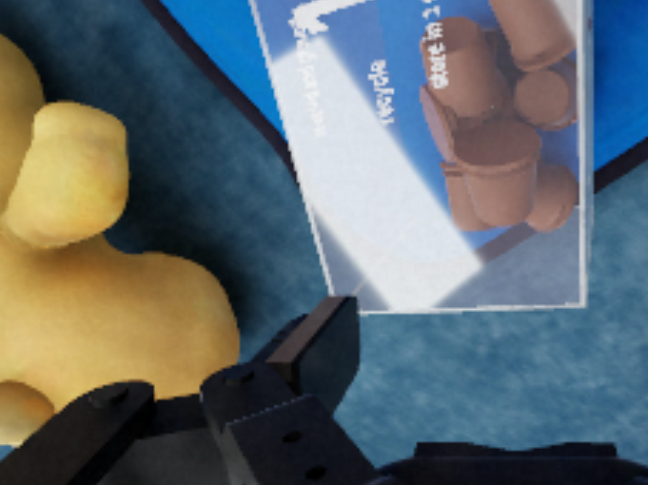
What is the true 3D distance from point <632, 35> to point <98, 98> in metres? Around 0.243 m
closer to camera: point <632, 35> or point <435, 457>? Point <435, 457>
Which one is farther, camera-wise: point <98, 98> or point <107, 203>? Point <98, 98>
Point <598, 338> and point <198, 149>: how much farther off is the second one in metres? Around 0.060 m
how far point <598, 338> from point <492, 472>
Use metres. Around 0.187 m
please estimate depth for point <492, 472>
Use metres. Around 0.075 m
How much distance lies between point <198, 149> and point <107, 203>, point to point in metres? Around 0.054 m
